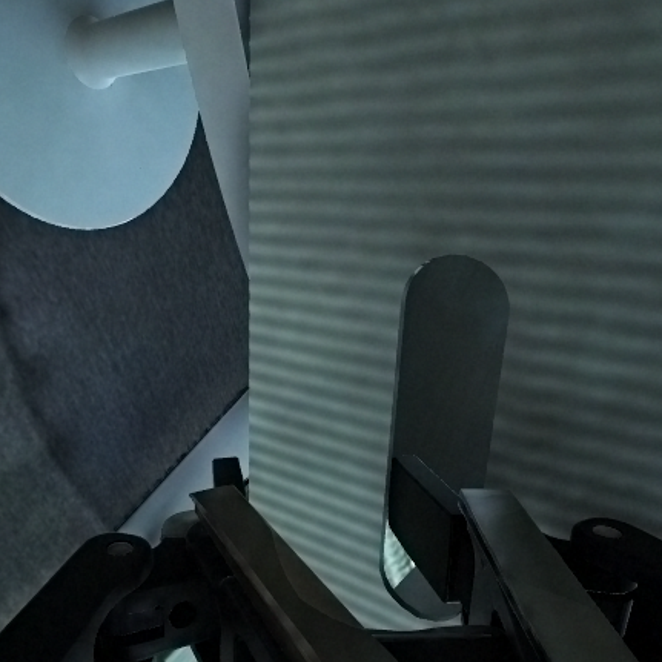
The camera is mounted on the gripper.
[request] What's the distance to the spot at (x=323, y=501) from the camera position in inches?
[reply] 6.9
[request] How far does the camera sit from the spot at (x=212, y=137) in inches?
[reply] 7.0
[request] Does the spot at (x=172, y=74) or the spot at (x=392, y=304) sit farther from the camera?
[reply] spot at (x=172, y=74)
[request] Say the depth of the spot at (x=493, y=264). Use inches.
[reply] 5.5
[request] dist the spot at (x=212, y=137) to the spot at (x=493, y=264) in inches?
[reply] 3.6
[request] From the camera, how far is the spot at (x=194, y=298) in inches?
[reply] 46.7
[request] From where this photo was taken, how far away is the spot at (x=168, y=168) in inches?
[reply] 41.9
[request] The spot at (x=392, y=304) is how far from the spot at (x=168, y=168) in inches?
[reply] 39.6
